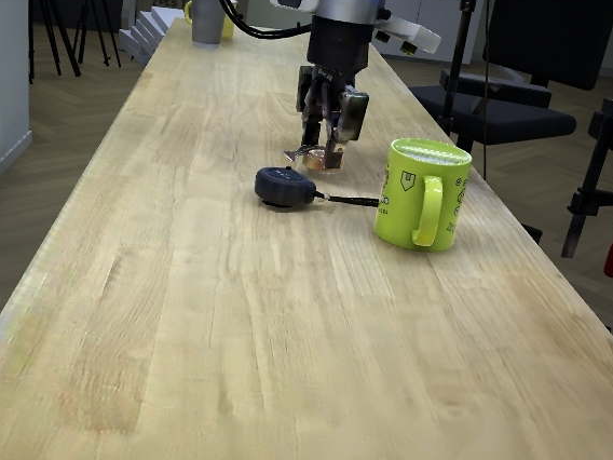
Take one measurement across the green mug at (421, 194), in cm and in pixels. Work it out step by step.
Actual size: about 8.2 cm
Opposite edges: (382, 187), (461, 203)
Apparent size = sqrt((461 - 382)^2 + (203 - 187)^2) = 81 px
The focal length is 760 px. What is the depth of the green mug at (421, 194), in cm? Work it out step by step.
Depth = focal length * actual size / apparent size = 760 * 8.2 / 81 = 76.9 cm
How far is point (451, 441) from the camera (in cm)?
50.4
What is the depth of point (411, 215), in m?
0.766
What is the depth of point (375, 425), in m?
0.509
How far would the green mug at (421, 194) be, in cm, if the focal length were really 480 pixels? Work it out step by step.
Depth = focal length * actual size / apparent size = 480 * 8.2 / 81 = 48.6 cm
